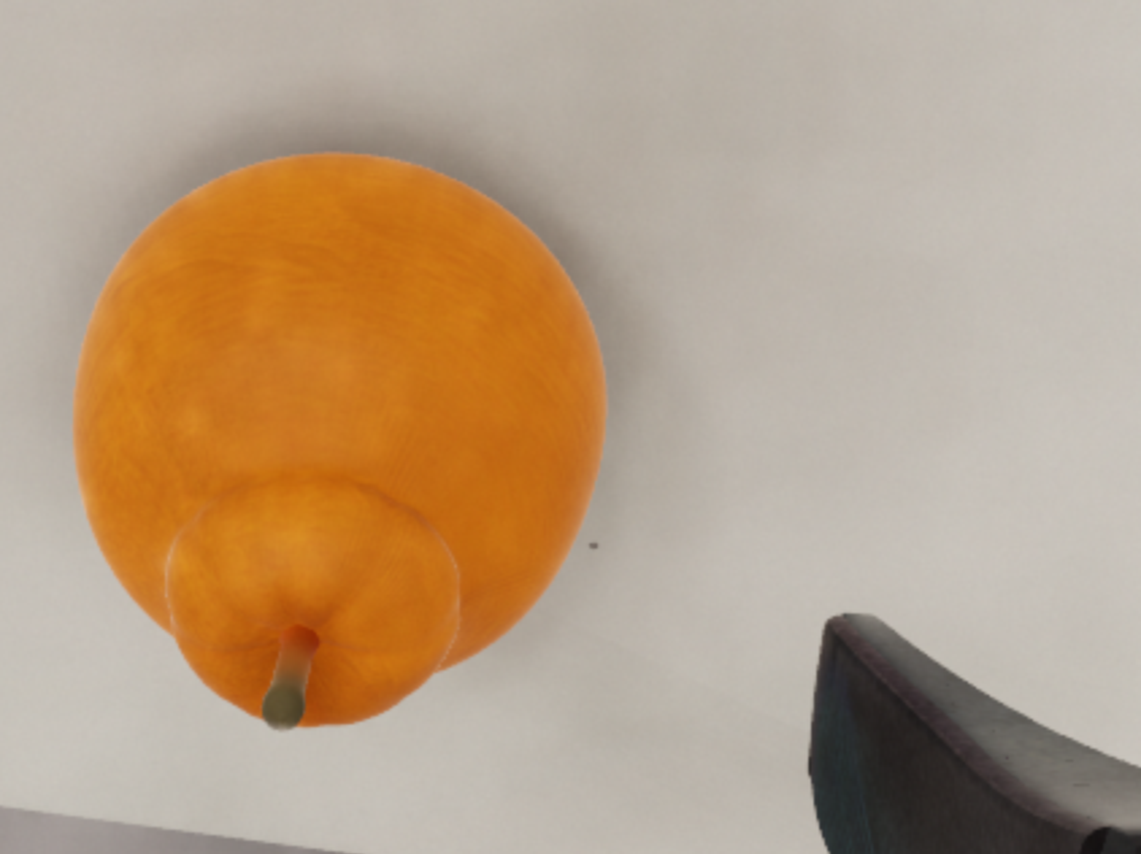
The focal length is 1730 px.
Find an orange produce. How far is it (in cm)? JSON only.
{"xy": [323, 455], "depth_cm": 23.1}
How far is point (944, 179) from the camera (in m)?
0.274
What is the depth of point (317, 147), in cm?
27.0
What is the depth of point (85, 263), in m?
0.284
